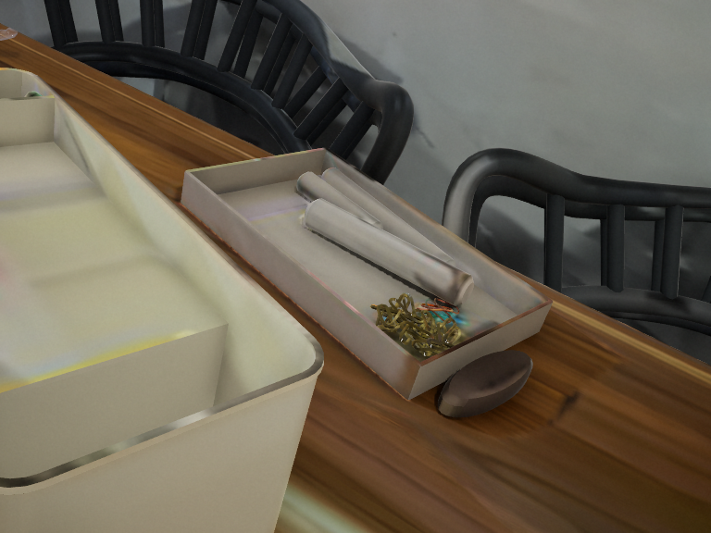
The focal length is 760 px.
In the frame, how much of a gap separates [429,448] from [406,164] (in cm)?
45.1

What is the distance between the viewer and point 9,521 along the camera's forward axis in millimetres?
169

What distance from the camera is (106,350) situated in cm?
23.7

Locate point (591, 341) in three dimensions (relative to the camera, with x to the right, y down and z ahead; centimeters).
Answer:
(14.1, 4.5, 45.4)

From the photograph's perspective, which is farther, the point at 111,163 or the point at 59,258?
the point at 111,163

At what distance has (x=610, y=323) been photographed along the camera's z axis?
18.78 inches

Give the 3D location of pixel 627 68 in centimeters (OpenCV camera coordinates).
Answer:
(22.4, -16.3, 62.5)

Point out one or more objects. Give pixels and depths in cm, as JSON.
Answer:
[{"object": "whitish cylinder", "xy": [346, 233], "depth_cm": 45.8}]

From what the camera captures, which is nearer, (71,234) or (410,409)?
(71,234)

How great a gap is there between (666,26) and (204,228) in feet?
1.318

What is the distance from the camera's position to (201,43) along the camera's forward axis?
769 millimetres

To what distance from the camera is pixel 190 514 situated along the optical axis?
0.215m

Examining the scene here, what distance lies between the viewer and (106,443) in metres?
0.254

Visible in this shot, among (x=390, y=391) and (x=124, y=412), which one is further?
(x=390, y=391)

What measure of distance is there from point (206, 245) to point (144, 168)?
0.260 metres

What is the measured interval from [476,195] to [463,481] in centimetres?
26.9

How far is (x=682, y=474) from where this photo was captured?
37.3 cm

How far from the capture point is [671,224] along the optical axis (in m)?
0.567
